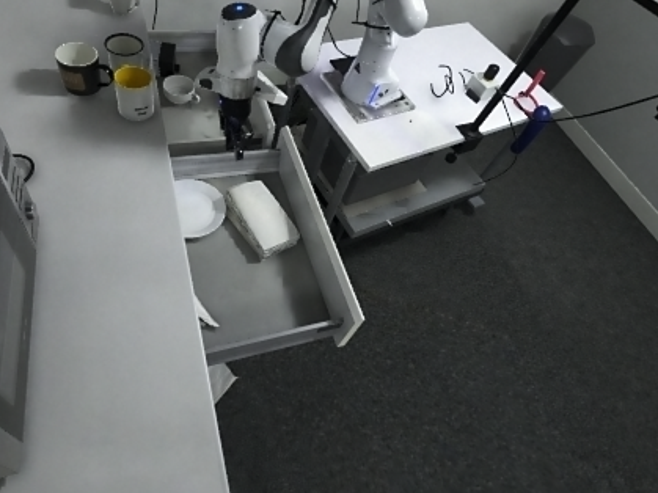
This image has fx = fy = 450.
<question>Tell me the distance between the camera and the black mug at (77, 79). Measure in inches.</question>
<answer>40.9</answer>
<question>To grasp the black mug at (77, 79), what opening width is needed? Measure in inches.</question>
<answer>4.1</answer>
